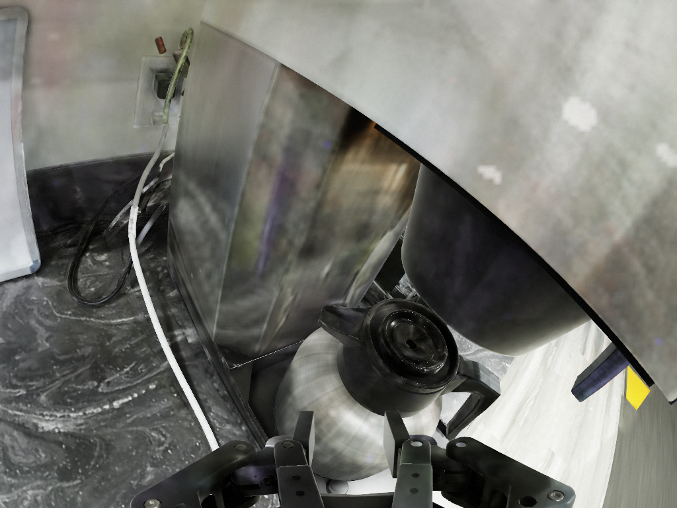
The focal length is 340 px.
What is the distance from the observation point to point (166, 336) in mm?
371

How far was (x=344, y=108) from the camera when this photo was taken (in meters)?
0.19

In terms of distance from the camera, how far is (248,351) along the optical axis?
344mm

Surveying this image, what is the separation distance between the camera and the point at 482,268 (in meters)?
0.14

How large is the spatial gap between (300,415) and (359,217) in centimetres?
17.1

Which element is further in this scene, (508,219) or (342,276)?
(342,276)

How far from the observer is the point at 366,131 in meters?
0.21

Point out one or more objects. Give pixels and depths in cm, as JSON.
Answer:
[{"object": "white cable", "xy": [132, 225], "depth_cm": 38.0}]

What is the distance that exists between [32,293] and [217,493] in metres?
0.43

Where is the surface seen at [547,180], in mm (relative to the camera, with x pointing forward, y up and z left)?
(87, 22, -64)

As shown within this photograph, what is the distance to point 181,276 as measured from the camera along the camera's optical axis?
39.6 centimetres

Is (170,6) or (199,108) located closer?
(199,108)

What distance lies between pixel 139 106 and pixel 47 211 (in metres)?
0.22

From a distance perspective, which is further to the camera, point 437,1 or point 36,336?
point 36,336

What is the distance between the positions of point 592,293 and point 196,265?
1.130ft

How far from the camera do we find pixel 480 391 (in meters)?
0.28

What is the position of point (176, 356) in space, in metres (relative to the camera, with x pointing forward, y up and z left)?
(0.357, -0.122, 0.194)

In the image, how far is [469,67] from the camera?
0.10 m
